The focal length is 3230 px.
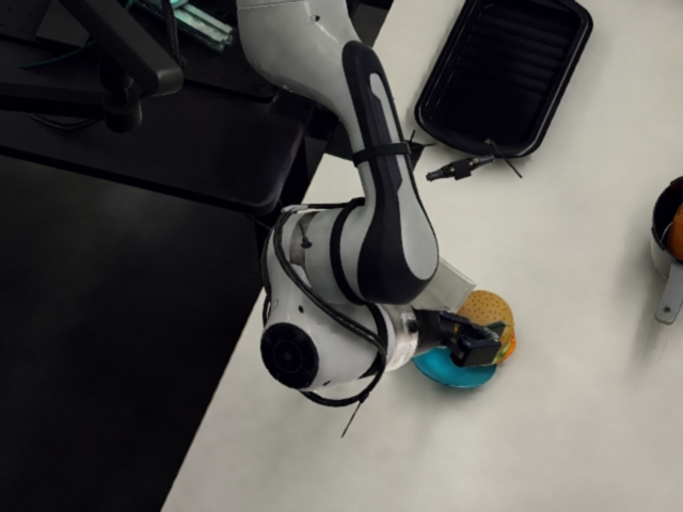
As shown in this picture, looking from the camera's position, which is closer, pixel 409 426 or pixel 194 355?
pixel 409 426

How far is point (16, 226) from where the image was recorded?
4.642 m

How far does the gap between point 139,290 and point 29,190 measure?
0.801ft

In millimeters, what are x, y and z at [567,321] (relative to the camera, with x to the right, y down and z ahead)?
(251, 73, 3599)

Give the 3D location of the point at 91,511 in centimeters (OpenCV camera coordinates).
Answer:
(-33.8, 34.6, 437.1)

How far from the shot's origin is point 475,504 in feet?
11.394

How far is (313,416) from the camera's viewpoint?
354.4cm

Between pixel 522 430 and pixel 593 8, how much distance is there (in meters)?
0.593

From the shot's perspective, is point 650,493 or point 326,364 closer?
point 326,364

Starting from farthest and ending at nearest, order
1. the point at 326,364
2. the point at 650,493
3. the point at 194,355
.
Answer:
the point at 194,355 > the point at 650,493 > the point at 326,364

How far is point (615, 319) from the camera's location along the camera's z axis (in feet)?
11.803

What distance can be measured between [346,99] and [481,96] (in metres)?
0.603

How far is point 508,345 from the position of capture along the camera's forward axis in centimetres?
355.8

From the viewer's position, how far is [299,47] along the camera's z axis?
3203 mm

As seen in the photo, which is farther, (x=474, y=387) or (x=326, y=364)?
(x=474, y=387)

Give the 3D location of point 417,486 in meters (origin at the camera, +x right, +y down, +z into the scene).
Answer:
(0.082, 0.249, 3.488)

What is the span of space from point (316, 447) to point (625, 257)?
0.423 metres

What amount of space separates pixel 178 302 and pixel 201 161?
839 millimetres

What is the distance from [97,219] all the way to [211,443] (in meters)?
1.161

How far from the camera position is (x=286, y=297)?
3226mm

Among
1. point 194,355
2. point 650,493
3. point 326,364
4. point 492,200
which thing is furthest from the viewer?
point 194,355

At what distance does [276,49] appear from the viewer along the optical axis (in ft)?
10.537

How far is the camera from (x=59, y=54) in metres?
3.835
